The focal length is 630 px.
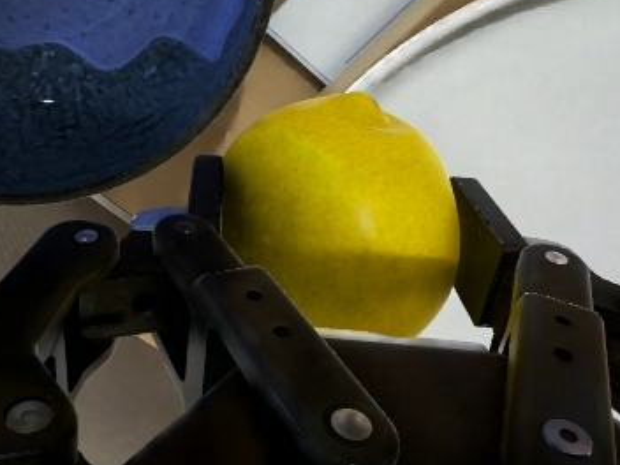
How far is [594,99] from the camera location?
227mm

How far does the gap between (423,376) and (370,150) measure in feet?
0.20

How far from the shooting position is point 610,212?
0.26 metres

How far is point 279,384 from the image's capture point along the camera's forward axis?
82mm

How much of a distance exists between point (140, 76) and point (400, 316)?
0.484ft

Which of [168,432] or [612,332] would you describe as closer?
[168,432]

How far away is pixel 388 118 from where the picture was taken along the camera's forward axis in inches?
6.43

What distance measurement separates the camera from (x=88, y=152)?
22.4cm

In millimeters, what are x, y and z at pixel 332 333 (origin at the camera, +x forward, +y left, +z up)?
(104, -3, -16)

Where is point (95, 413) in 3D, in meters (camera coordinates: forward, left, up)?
(0.376, 0.132, -0.111)

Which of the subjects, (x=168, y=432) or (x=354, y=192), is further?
(x=354, y=192)

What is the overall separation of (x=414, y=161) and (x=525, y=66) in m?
0.10

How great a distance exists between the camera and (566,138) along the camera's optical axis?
0.773 feet

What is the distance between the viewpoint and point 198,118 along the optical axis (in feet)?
0.67

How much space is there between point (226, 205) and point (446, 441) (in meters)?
0.09

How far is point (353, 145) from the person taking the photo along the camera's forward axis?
0.14m

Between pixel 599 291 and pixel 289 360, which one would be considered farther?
pixel 599 291

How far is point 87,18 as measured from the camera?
0.23m

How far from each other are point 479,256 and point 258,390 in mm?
80

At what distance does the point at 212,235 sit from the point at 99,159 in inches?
4.76

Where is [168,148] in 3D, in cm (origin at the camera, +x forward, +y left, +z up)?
(20.8, 4.8, 2.9)
